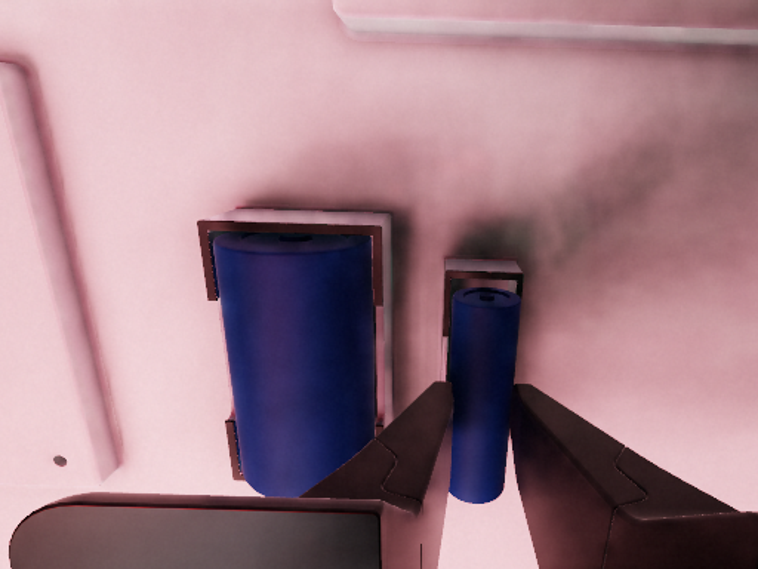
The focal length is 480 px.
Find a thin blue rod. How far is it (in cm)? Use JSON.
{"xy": [496, 313], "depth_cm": 9.7}
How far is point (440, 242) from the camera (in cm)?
12.1
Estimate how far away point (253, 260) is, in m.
0.09
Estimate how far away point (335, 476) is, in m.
0.06
